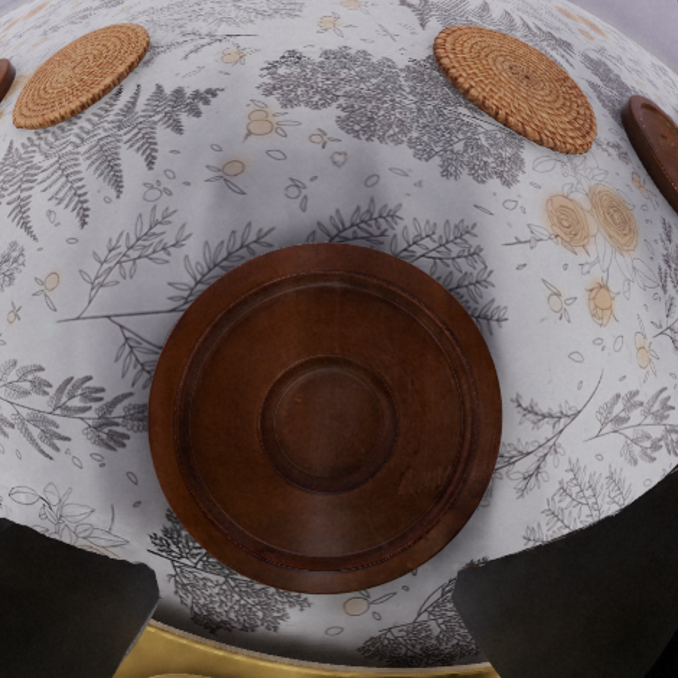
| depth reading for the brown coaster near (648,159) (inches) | 5.5 |
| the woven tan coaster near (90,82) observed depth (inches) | 4.5 |
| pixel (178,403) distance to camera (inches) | 3.6 |
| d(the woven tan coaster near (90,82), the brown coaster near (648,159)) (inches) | 13.3 |
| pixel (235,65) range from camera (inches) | 5.1 |
